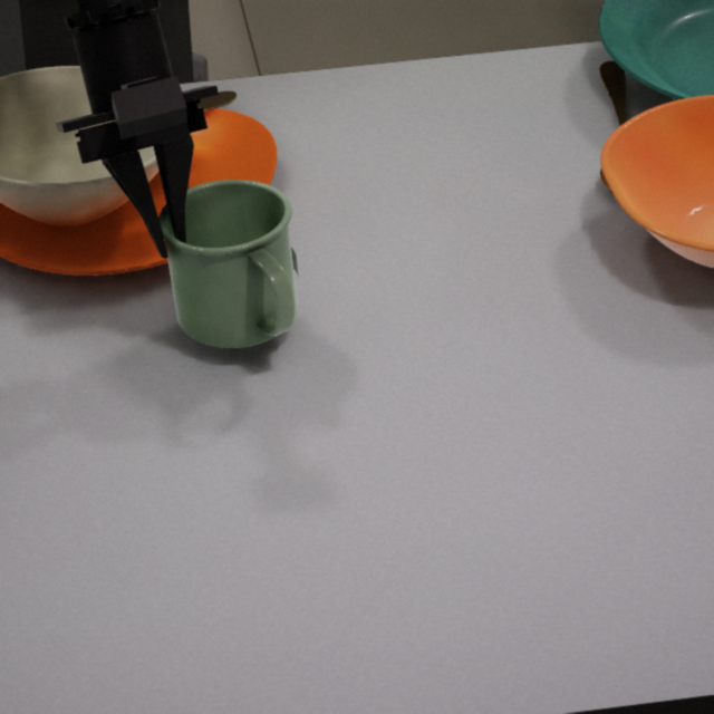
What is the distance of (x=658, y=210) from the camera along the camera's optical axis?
203.6 centimetres

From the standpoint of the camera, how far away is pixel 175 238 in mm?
1905

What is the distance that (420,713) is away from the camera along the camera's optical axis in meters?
1.651

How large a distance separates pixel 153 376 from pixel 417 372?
0.175 m

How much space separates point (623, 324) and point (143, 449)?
1.117 feet

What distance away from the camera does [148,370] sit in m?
1.929

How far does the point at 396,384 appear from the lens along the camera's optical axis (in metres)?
1.908

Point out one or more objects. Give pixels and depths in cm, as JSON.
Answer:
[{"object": "green mug", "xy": [232, 308], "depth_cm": 189.9}, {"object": "gold spoon", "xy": [606, 69], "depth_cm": 222.7}]

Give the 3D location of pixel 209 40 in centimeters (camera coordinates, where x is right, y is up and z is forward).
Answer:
(-19.4, 41.5, 380.9)

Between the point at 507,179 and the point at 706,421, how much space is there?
0.318 metres

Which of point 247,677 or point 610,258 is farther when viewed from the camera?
point 610,258

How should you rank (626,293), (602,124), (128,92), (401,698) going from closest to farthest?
(401,698), (128,92), (626,293), (602,124)

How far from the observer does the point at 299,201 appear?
209.3 cm

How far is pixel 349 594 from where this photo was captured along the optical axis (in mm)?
1738

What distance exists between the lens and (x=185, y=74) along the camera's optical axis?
2783 millimetres

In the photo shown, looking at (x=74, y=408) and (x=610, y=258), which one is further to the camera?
(x=610, y=258)

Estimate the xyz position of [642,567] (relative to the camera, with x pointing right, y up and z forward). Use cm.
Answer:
(17.2, -12.7, 175.0)

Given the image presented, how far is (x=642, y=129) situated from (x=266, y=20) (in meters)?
1.845
